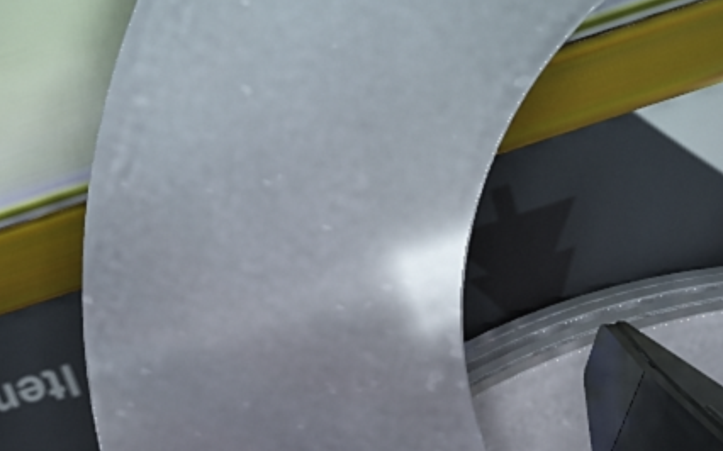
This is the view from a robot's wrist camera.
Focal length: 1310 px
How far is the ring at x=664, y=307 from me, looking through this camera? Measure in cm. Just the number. 17.5
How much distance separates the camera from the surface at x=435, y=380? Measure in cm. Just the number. 16.7
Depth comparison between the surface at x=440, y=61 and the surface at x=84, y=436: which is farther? surface at x=84, y=436
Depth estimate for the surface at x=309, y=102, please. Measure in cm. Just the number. 16.2
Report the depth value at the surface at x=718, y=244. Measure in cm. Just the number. 18.6
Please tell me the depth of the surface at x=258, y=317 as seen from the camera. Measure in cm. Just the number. 16.5
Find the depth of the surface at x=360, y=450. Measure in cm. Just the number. 16.8
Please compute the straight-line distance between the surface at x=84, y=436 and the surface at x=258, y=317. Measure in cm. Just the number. 4.1
